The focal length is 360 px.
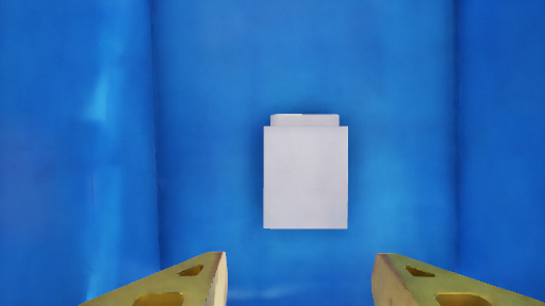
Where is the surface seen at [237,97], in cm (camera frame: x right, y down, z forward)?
(-1.4, -2.3, 14.9)

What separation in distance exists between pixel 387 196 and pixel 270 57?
7.5 cm

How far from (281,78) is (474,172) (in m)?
0.08

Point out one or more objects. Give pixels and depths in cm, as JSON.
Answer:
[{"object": "small white toy brick", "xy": [309, 146], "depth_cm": 13.4}]

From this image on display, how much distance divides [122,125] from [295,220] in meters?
0.07

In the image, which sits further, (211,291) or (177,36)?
(177,36)

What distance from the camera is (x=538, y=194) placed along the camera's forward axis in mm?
106

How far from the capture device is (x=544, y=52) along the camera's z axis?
0.10 meters

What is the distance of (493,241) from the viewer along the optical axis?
0.13m

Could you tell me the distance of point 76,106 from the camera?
0.09m

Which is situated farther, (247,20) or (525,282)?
(247,20)

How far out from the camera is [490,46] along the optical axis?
127 millimetres

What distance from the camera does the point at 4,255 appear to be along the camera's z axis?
6.7 cm

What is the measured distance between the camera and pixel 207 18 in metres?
0.15

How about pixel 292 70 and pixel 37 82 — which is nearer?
pixel 37 82

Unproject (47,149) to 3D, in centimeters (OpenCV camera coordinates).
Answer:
(-5.0, -0.1, 8.0)

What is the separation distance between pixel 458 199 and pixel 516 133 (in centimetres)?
4.3

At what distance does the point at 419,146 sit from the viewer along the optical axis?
15.0cm
